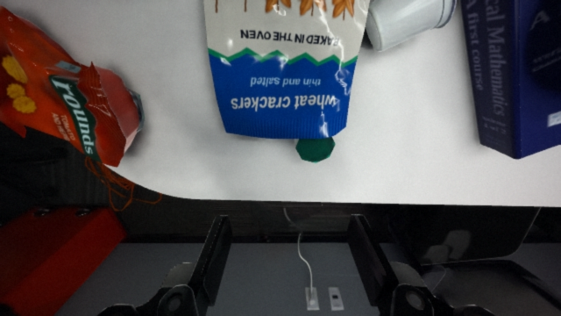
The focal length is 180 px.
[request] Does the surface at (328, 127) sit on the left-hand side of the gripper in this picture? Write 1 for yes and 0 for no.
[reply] 0
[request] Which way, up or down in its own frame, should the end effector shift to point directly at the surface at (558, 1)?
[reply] up
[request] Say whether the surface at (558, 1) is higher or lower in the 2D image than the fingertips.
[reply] higher
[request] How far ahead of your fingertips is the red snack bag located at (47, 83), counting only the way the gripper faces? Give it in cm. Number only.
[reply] 8.9
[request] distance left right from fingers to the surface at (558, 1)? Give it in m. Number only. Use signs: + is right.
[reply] +0.187
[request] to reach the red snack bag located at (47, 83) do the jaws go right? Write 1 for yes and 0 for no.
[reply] 0
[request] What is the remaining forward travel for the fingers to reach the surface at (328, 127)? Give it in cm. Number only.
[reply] 6.9
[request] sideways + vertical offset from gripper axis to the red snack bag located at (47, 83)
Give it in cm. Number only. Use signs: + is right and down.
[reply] (-21.3, -6.6)
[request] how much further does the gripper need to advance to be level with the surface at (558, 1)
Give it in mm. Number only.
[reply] 79
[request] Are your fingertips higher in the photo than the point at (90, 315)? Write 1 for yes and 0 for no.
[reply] 1
